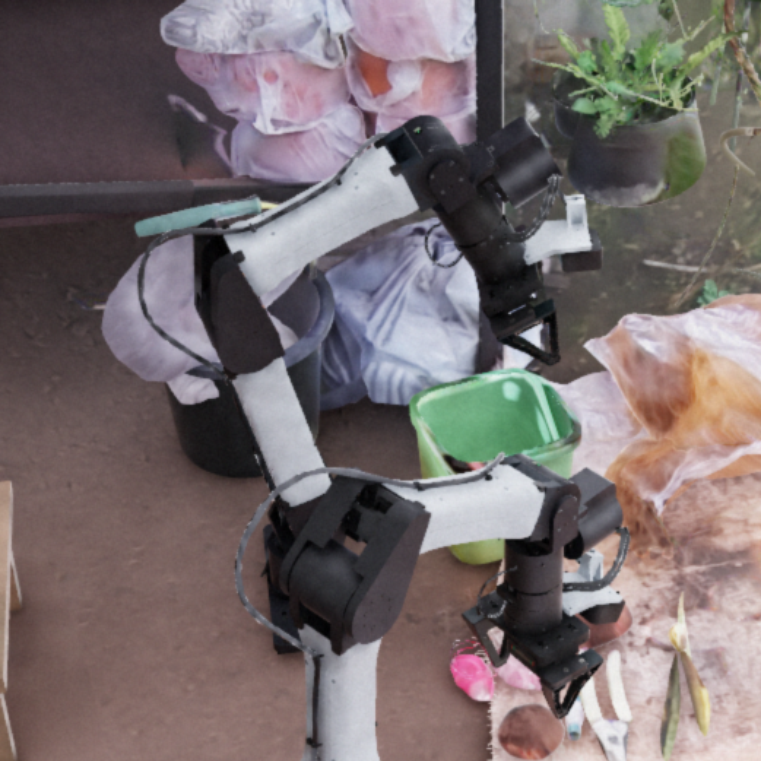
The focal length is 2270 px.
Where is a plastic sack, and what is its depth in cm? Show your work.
Position in the image: (263, 79)
Edges: (206, 90), (350, 93)
Apparent span = sqrt((350 - 206)^2 + (93 - 90)^2) = 144 px
True span ≈ 16.0 cm
Distance = focal length * true span / apparent span = 2270 * 16.0 / 144 = 252.2 cm
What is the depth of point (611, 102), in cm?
256.9
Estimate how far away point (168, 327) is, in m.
2.518
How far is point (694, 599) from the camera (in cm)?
250.2
